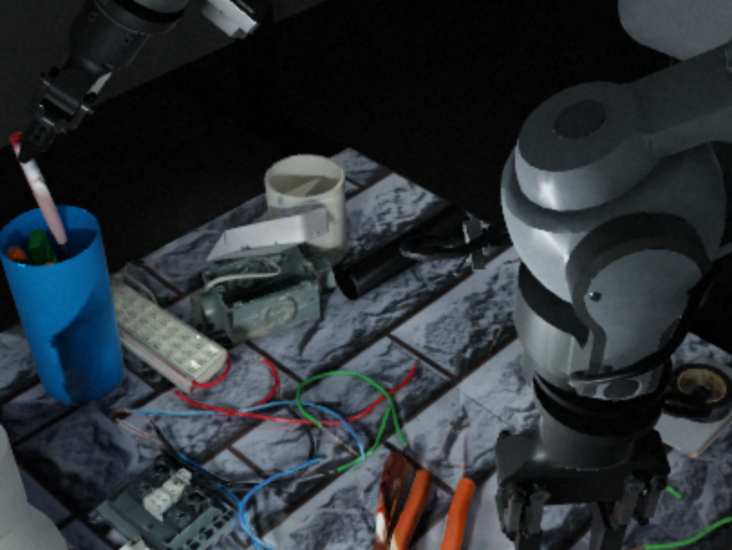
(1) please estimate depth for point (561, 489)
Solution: 61.7 centimetres
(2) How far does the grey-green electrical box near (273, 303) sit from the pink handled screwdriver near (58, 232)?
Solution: 21.7 centimetres
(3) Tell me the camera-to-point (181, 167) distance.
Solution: 263.4 centimetres
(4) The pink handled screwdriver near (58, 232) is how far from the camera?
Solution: 94.8 centimetres
